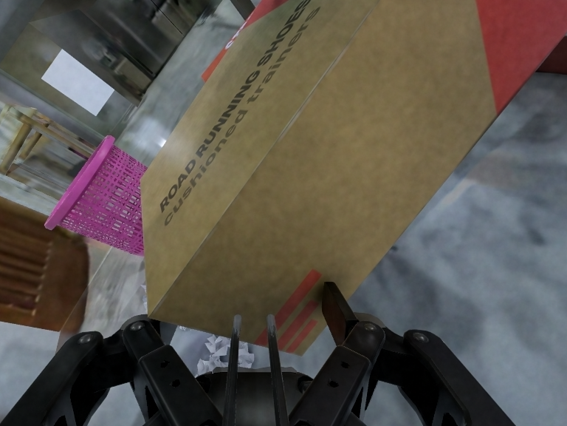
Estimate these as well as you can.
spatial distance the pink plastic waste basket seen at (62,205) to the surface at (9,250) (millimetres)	763
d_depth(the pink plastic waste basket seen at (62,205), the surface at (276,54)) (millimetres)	393
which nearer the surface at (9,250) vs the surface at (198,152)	surface at (198,152)
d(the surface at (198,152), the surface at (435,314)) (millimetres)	311
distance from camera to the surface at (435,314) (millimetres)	308
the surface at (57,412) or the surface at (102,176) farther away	surface at (102,176)
